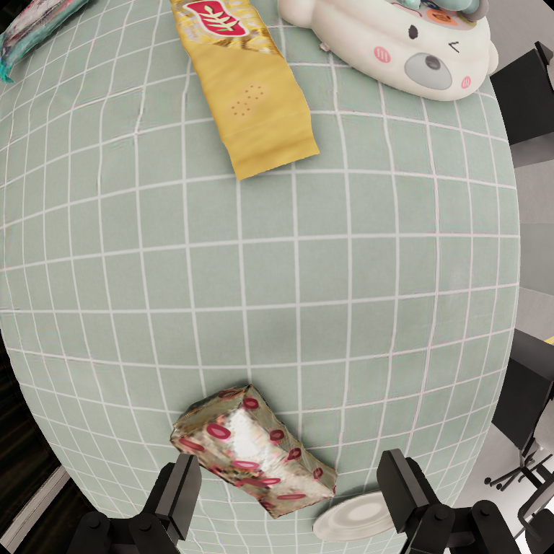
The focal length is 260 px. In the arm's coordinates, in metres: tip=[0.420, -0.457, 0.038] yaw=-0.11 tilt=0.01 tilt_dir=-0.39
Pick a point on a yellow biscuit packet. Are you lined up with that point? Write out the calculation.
Yellow biscuit packet: at (244, 97)
Spot straight below the gripper: (283, 371)
Offset right in the picture: about -0.024 m
Offset up in the picture: about 0.186 m
Picture right, in the arm's axes = (cos(yaw), sin(yaw)) = (cos(-0.11), sin(-0.11)) = (0.994, -0.110)
Picture up, in the arm's axes = (-sin(yaw), cos(yaw)) = (0.110, 0.994)
Move = offset right * picture right + offset up * picture up = -0.024 * (0.994, -0.110) + 0.186 * (0.110, 0.994) = (-0.003, 0.188) m
New position = tip + move = (0.420, -0.457) + (-0.003, 0.188) = (0.417, -0.269) m
Distance to move = sqrt((-0.003)^2 + 0.188^2) = 0.188 m
Lined up (within 0.02 m)? 0.188 >= 0.02, so no
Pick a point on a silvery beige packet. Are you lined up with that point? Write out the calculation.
Silvery beige packet: at (249, 445)
Spot straight below the gripper: (283, 371)
Offset right in the picture: about -0.027 m
Offset up in the picture: about -0.051 m
Picture right, in the arm's axes = (cos(yaw), sin(yaw)) = (cos(-0.11), sin(-0.11)) = (0.994, -0.110)
Picture up, in the arm's axes = (-sin(yaw), cos(yaw)) = (0.110, 0.994)
Move = offset right * picture right + offset up * picture up = -0.027 * (0.994, -0.110) + (-0.051) * (0.110, 0.994) = (-0.032, -0.048) m
New position = tip + move = (0.420, -0.457) + (-0.032, -0.048) = (0.388, -0.505) m
Distance to move = sqrt((-0.032)^2 + (-0.048)^2) = 0.058 m
Lined up (within 0.02 m)? 0.058 >= 0.02, so no
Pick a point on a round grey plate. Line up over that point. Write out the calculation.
Round grey plate: at (337, 522)
Spot straight below the gripper: (283, 371)
Offset right in the picture: about 0.074 m
Offset up in the picture: about -0.250 m
Picture right, in the arm's axes = (cos(yaw), sin(yaw)) = (cos(-0.11), sin(-0.11)) = (0.994, -0.110)
Picture up, in the arm's axes = (-sin(yaw), cos(yaw)) = (0.110, 0.994)
Move = offset right * picture right + offset up * picture up = 0.074 * (0.994, -0.110) + (-0.250) * (0.110, 0.994) = (0.046, -0.257) m
New position = tip + move = (0.420, -0.457) + (0.046, -0.257) = (0.466, -0.714) m
Distance to move = sqrt(0.046^2 + (-0.257)^2) = 0.261 m
Lined up already (within 0.02 m)? 0.261 >= 0.02, so no
